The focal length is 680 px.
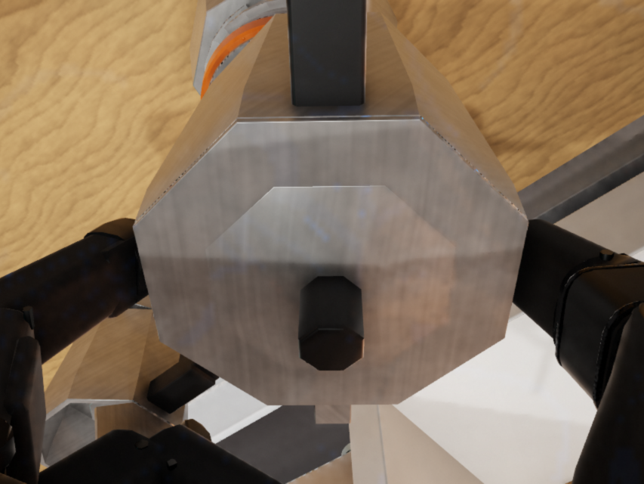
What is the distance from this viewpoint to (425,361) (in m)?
0.151

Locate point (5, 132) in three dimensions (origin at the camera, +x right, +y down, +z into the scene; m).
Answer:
(-0.137, -0.047, 0.293)

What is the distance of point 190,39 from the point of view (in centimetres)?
27.1

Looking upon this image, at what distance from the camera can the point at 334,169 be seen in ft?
0.396

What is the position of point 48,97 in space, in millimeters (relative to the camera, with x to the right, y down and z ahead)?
(-114, -60, 284)

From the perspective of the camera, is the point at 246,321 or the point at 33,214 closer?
the point at 246,321

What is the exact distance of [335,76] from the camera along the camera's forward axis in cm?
11.5

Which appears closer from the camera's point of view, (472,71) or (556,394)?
(472,71)

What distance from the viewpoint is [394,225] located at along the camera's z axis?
0.127 meters

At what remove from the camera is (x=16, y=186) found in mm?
309

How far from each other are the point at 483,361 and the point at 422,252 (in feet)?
0.589

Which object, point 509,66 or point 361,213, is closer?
point 361,213

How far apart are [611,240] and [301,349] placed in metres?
0.192

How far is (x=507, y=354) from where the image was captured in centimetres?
29.3

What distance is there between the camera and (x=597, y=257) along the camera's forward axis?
12.8 cm

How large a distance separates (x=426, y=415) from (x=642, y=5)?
0.197 meters

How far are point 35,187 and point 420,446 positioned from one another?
0.697ft
